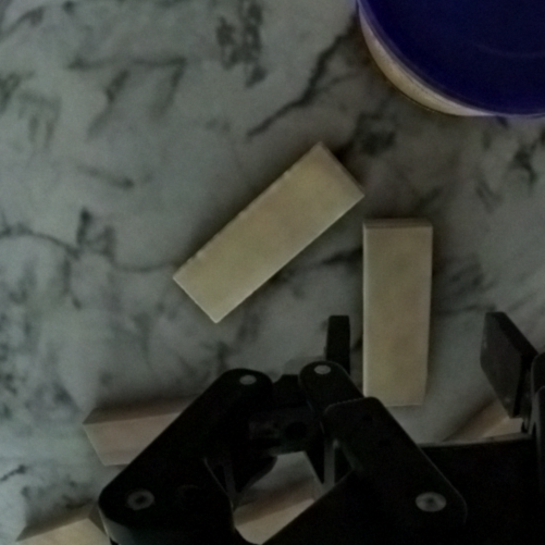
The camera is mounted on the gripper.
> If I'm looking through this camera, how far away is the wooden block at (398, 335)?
18.7 centimetres
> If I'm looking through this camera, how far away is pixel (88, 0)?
17.6 centimetres
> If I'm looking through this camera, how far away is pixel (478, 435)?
20.0 centimetres
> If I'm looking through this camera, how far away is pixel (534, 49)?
10.5 centimetres
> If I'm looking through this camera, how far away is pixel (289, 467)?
23.0 centimetres
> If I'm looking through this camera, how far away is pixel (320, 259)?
19.8 centimetres
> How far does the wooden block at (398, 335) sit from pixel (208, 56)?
13.0 centimetres
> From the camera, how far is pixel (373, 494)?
8.0 centimetres
